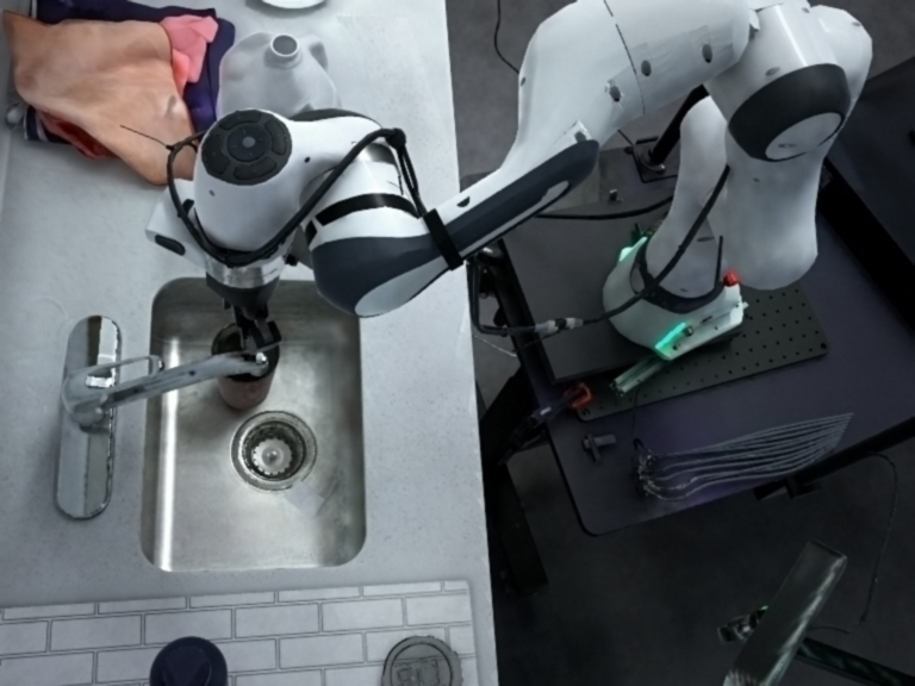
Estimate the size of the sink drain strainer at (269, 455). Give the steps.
Real size: about 8.2 cm
Opposite edges: (252, 473), (293, 432)
Size in the image = sqrt((293 - 252)^2 + (473 - 432)^2) = 58 px
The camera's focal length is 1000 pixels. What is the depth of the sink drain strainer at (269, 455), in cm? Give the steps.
Depth = focal length * real size / size in the image = 1000 * 8.2 / 58 = 141.4 cm
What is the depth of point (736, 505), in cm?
229.9
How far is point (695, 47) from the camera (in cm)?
79.8
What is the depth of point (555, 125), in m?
0.805
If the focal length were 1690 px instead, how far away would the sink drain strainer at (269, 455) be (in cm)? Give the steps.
Depth = focal length * real size / size in the image = 1690 * 8.2 / 58 = 238.9 cm
